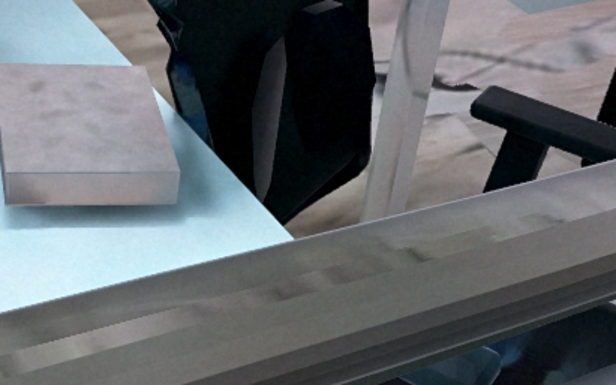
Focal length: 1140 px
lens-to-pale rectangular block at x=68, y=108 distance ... 119 cm
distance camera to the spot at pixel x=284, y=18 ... 147 cm
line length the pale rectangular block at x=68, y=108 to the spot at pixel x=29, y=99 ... 4 cm
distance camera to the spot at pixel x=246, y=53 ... 140 cm
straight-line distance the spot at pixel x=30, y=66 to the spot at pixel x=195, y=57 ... 19 cm
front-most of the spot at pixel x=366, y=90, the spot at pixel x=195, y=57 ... the spot at pixel x=195, y=57
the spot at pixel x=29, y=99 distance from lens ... 119 cm
